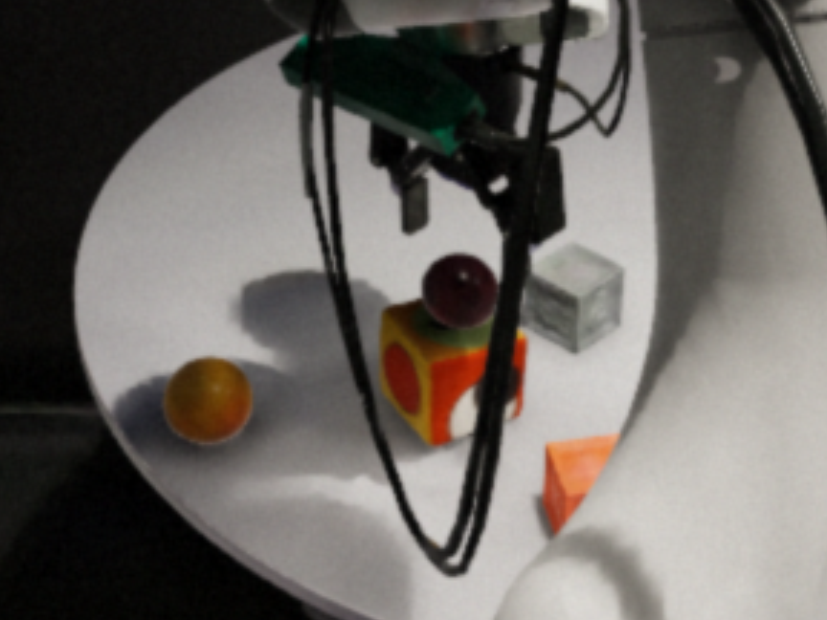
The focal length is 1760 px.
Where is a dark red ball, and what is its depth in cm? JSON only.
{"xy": [463, 276], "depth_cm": 117.8}
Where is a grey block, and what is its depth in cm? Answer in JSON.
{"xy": [592, 291], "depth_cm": 130.2}
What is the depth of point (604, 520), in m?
0.50
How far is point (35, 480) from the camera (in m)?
2.27
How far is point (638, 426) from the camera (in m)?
0.51
